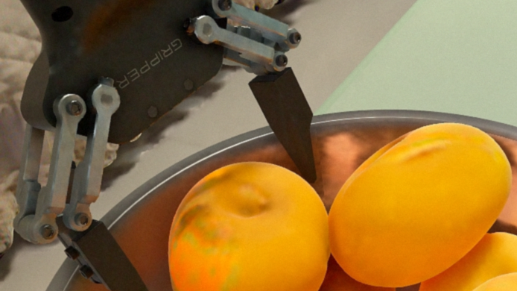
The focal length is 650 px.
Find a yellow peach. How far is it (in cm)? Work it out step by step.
Location: (270, 218)
Endpoints: (168, 246), (329, 238)
Size in pixels = √((329 - 168)² + (246 - 238)²) = 161 px
True size ≈ 7.1 cm
Depth = focal length · true size / size in pixels = 650 · 7.1 / 161 = 28.7 cm
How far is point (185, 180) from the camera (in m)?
0.327
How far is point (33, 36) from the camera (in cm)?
92.3
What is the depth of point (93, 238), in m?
0.249
